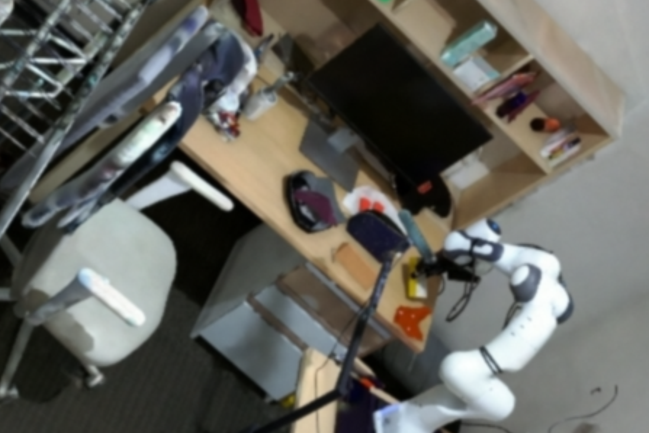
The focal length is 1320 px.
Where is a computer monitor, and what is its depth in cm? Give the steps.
Location: (365, 76)
Opposite edges: (321, 66), (431, 178)
Size in the image = sqrt((431 - 321)**2 + (178 - 66)**2) = 157 px
Physical size ~ 53.1 cm
Depth = focal length * physical size / size in the image = 1320 * 53.1 / 157 = 446.4 cm
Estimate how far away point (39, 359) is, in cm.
423.4
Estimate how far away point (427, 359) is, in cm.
522.5
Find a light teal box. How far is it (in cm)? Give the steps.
Location: (465, 45)
Opposite edges: (442, 60), (493, 24)
Size in the image = sqrt((493 - 442)**2 + (60 - 24)**2) = 62 px
Physical size ~ 20.5 cm
Depth = focal length * physical size / size in the image = 1320 * 20.5 / 62 = 436.5 cm
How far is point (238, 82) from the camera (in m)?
4.20
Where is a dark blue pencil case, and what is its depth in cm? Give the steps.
Location: (375, 240)
Opposite edges: (358, 242), (386, 215)
Size in the image = sqrt((386 - 358)**2 + (242 - 215)**2) = 39 px
Physical size ~ 12.8 cm
Depth = focal length * physical size / size in the image = 1320 * 12.8 / 39 = 433.2 cm
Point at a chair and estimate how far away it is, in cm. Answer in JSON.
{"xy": [87, 257], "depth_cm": 390.9}
